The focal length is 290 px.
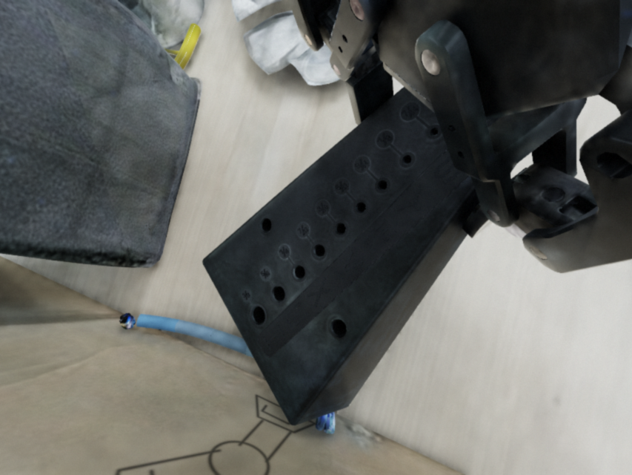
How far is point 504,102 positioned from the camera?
0.065m

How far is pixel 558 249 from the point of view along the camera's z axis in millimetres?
77

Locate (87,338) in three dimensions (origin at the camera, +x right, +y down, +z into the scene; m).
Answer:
(-0.185, 0.082, 0.232)

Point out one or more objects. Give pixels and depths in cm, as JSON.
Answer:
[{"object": "yellow curved bar", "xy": [185, 51], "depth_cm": 35.0}, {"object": "blue cord", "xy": [210, 336], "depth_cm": 26.7}]

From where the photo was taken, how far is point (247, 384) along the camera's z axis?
0.234 meters

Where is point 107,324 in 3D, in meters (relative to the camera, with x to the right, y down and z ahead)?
(-0.199, 0.083, 0.273)

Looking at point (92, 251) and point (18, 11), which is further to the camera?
point (92, 251)

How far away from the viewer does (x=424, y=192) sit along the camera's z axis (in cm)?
13.6

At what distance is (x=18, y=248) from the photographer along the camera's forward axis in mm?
210

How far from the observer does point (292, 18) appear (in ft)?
0.943

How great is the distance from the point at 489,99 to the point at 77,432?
0.206 meters

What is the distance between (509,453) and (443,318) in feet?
0.303

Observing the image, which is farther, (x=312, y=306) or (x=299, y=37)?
(x=299, y=37)

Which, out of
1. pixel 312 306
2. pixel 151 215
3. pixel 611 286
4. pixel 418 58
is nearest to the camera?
pixel 418 58

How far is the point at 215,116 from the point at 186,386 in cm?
27.6

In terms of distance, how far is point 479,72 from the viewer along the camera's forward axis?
0.065 meters

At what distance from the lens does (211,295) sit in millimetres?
290

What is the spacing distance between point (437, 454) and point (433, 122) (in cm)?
22.1
